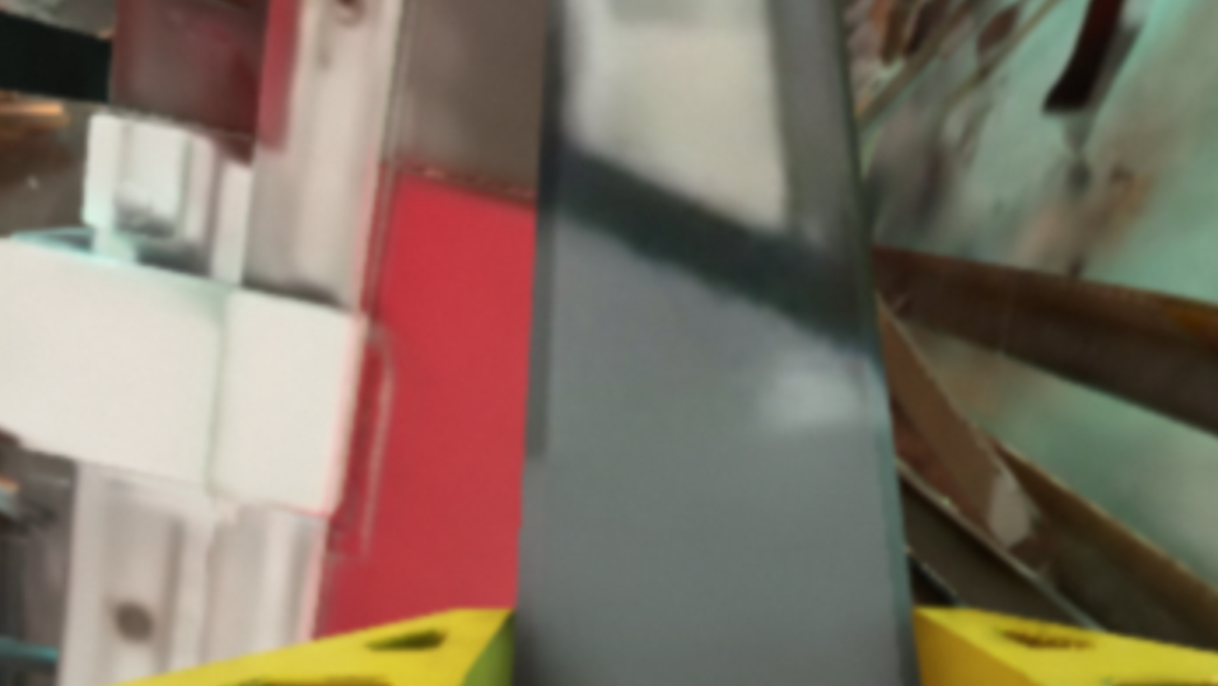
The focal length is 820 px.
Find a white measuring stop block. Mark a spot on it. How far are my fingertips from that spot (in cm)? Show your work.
Where the fingertips would meet: pixel (707, 665), depth ≈ 7.7 cm
White measuring stop block: pixel (148, 337), depth ≈ 19.4 cm
Ahead = object depth − fingertip depth = 19.4 − 7.7 = 11.7 cm
Right of the fingertips ≈ -11.9 cm
Down from the fingertips ≈ -3.1 cm
Distance = √(ahead² + right² + down²) = √(11.7² + (-11.9)² + (-3.1)²) = 17.0 cm
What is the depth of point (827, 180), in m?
0.09
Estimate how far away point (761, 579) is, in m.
0.07
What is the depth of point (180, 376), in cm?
19.6
